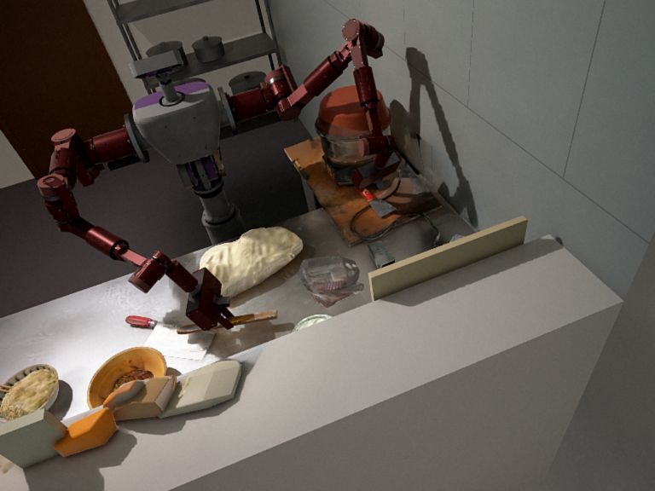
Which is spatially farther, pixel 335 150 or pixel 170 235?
pixel 170 235

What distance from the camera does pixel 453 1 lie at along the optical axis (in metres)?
1.245

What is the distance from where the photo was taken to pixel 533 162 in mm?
1154

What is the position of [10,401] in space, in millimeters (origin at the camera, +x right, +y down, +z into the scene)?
(-878, 431, 1302)

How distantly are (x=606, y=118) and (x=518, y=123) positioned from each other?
0.911ft

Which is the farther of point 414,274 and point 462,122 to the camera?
point 462,122

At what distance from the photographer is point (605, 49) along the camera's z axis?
84.3 cm

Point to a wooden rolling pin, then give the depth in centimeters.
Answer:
[257,319], 139.0 centimeters

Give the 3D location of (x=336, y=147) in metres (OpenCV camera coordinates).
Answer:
(0.034, -0.370, 1.766)

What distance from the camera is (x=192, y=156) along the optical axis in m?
1.683

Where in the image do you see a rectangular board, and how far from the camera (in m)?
(514, 233), 1.156 m

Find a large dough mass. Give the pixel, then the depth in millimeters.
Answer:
[255, 257], 1520 millimeters

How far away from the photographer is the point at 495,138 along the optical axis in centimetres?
127.4

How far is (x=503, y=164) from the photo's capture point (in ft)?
4.207

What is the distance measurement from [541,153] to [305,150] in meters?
1.168

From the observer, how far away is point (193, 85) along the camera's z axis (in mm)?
1639

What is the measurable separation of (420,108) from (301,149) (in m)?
0.631

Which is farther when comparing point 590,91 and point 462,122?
point 462,122

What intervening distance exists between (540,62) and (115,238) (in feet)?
3.661

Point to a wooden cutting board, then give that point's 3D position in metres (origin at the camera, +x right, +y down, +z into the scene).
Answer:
(343, 211), at (0.059, -0.125, 1.746)

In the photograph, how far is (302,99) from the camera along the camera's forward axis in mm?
1648
